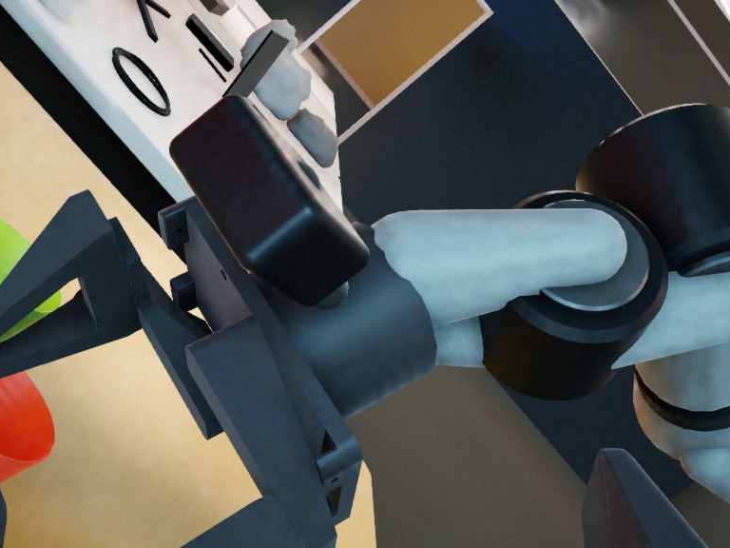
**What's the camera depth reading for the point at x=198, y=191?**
Around 227 millimeters.

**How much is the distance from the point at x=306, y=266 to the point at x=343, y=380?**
Around 76 millimeters.

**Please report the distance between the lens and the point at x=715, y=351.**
Around 407 millimeters.

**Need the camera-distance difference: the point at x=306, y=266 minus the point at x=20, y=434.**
Around -234 millimeters.

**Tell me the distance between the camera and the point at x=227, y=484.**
Around 801 millimeters.

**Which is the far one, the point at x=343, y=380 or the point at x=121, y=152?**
The point at x=121, y=152.

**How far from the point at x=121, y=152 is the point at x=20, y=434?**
Around 1246 millimeters.

